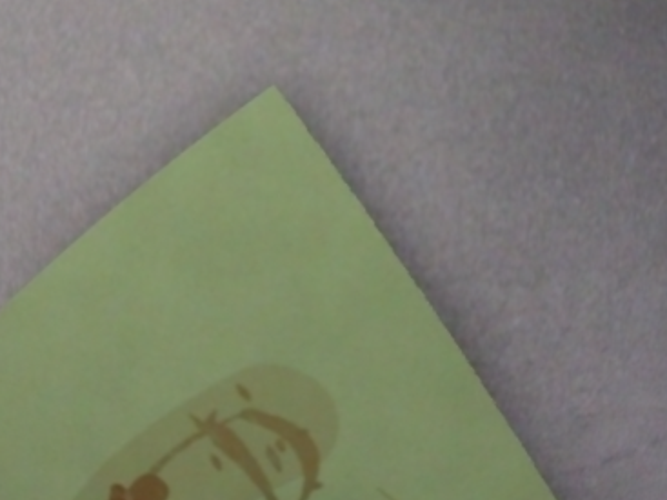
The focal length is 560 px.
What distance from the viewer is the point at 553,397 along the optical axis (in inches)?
5.90

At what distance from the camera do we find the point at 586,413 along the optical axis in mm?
151

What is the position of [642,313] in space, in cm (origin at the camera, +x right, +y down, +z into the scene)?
(8.9, 1.7, 14.5)

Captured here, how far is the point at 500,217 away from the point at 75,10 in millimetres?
122

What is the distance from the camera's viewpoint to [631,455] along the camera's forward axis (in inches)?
6.11

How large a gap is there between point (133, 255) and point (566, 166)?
10.7 cm

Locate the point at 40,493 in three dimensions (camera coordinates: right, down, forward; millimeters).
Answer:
(-76, 62, 122)

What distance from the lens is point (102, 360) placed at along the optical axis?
4.57 inches

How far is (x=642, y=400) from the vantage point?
0.15 m

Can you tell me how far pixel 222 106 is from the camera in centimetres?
13.3

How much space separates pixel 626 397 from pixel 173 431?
0.423 ft

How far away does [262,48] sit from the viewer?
0.13 metres

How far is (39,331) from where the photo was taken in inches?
4.50

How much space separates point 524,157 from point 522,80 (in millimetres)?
19

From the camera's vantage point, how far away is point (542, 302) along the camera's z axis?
0.14m

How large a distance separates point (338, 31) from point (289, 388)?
3.30 inches

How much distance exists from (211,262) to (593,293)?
10.1 cm

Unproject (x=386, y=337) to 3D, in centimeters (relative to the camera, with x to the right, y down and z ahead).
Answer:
(1.1, 1.8, 11.7)
